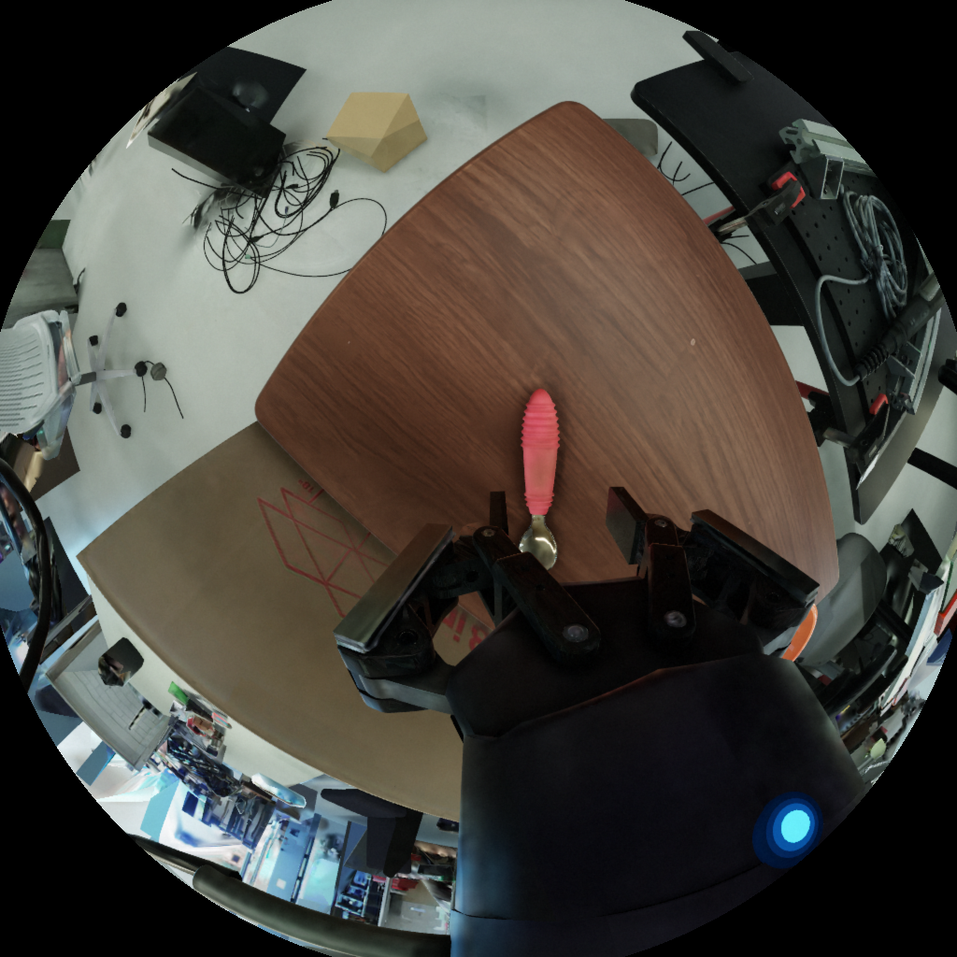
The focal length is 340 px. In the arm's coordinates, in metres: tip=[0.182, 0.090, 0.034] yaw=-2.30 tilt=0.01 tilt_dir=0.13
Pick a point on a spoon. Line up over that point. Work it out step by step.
Spoon: pixel (543, 470)
Going straight down, the gripper lands at: (544, 472)
Gap right in the image ≈ -0.001 m
Gap up in the image ≈ 0.001 m
Image right, in the arm's axes = (cos(yaw), sin(yaw)) = (cos(-2.30), sin(-2.30)) = (-0.666, -0.746)
Image up, in the arm's axes = (-sin(yaw), cos(yaw)) = (0.746, -0.666)
Move = gap right × image right + gap up × image up = -0.001 × (-0.666, -0.746) + 0.001 × (0.746, -0.666) = (0.001, 0.000) m
Goal = tip + move = (0.182, 0.090) + (0.001, 0.000) = (0.183, 0.090) m
Distance to move = √(0.001² + 0.000²) = 0.001 m
Lined up to begin with (within 0.02 m)? 0.001 < 0.02, so yes
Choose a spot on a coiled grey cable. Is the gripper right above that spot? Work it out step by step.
Coiled grey cable: pixel (824, 343)
Going straight down, the gripper lands at: (544, 472)
Gap right in the image ≈ 0.258 m
Gap up in the image ≈ 0.106 m
Image right, in the arm's axes = (cos(yaw), sin(yaw)) = (cos(-2.30), sin(-2.30)) = (-0.666, -0.746)
Image up, in the arm's axes = (-sin(yaw), cos(yaw)) = (0.746, -0.666)
Move = gap right × image right + gap up × image up = 0.258 × (-0.666, -0.746) + 0.106 × (0.746, -0.666) = (-0.093, -0.263) m
Goal = tip + move = (0.182, 0.090) + (-0.093, -0.263) = (0.089, -0.173) m
Distance to move = √((-0.093)² + (-0.263)²) = 0.279 m
Lined up (within 0.02 m)? 0.279 ≥ 0.02, so no
